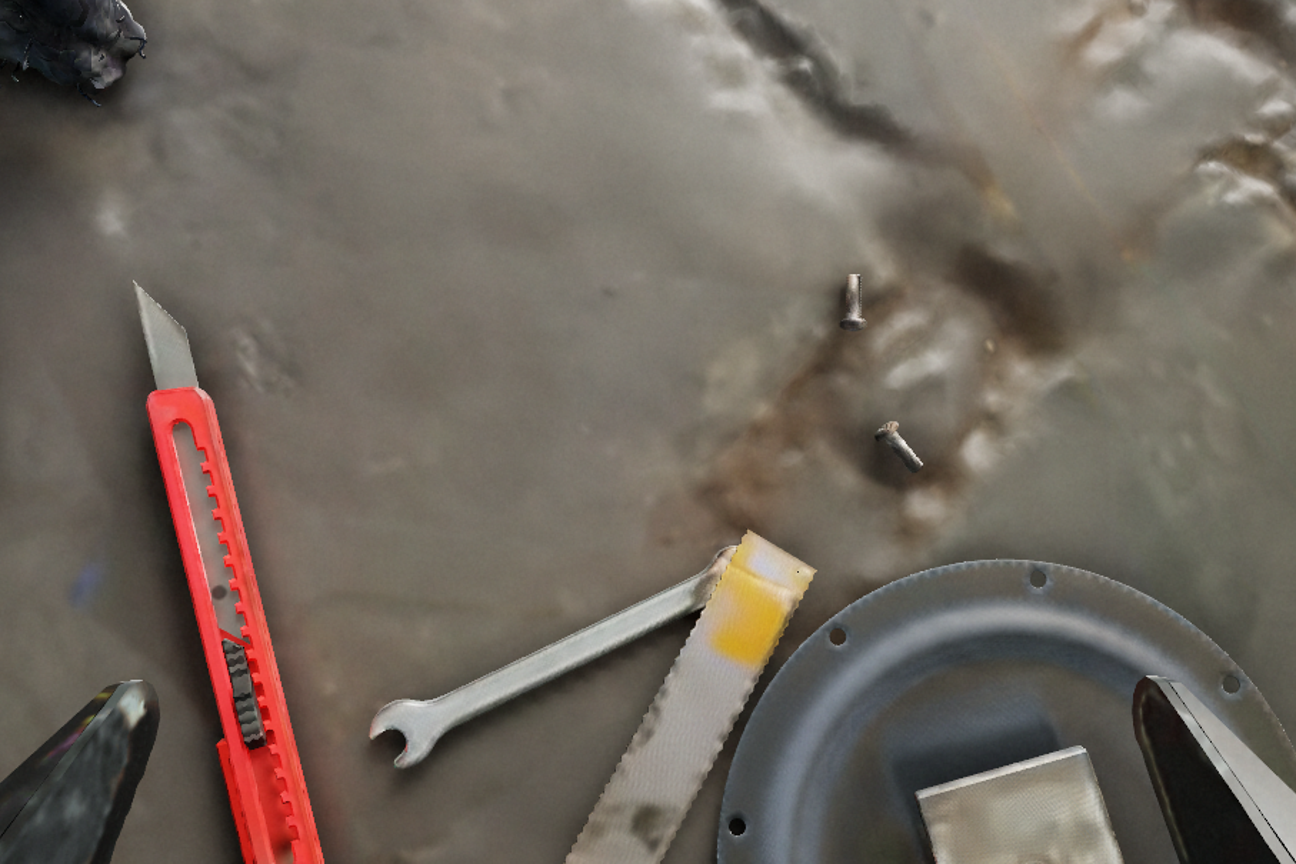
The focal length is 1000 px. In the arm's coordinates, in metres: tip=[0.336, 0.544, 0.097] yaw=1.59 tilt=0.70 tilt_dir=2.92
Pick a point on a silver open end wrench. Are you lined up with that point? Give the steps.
Silver open end wrench: at (475, 694)
Spot straight below the gripper: (555, 546)
Error right in the image ≈ -0.018 m
Error up in the image ≈ -0.033 m
Image right, in the arm's axes = (cos(yaw), sin(yaw)) = (cos(1.59), sin(1.59)) = (-0.019, 1.000)
Image up, in the arm's axes = (-sin(yaw), cos(yaw)) = (-1.000, -0.019)
Move = error right × image right + error up × image up = -0.018 × (-0.019, 1.000) + (-0.033) × (-1.000, -0.019) = (0.033, -0.017) m
Target = tip + move = (0.336, 0.544) + (0.033, -0.017) = (0.369, 0.527) m
Length of the move = √(0.033² + (-0.017)²) = 0.037 m
Lined up (within 0.02 m)? 0.037 ≥ 0.02, so no
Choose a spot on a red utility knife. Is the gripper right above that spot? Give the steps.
Red utility knife: at (210, 516)
Spot straight below the gripper: (555, 546)
Error right in the image ≈ -0.075 m
Error up in the image ≈ 0.007 m
Image right, in the arm's axes = (cos(yaw), sin(yaw)) = (cos(1.59), sin(1.59)) = (-0.019, 1.000)
Image up, in the arm's axes = (-sin(yaw), cos(yaw)) = (-1.000, -0.019)
Move = error right × image right + error up × image up = -0.075 × (-0.019, 1.000) + 0.007 × (-1.000, -0.019) = (-0.006, -0.075) m
Target = tip + move = (0.336, 0.544) + (-0.006, -0.075) = (0.330, 0.469) m
Length of the move = √((-0.006)² + (-0.075)²) = 0.075 m
Lined up (within 0.02 m)? 0.075 ≥ 0.02, so no
